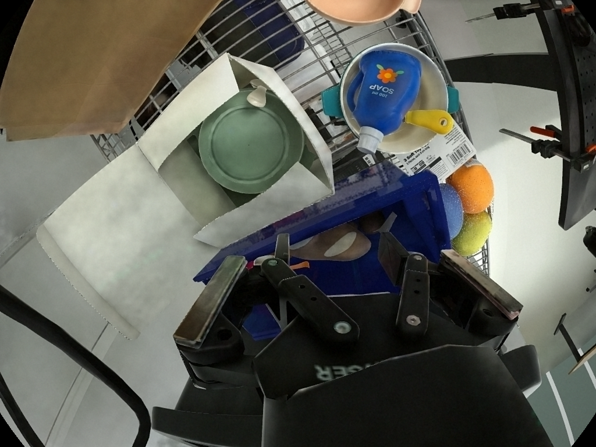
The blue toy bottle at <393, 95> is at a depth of 20.4 centimeters.
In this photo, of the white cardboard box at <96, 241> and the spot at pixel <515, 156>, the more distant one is the spot at pixel <515, 156>.
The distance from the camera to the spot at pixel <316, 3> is 20.4 centimeters.
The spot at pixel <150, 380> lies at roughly 65.7 centimeters from the camera.
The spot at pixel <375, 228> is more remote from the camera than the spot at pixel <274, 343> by 24.9 centimeters.
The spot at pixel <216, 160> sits 21.9 centimeters from the camera.
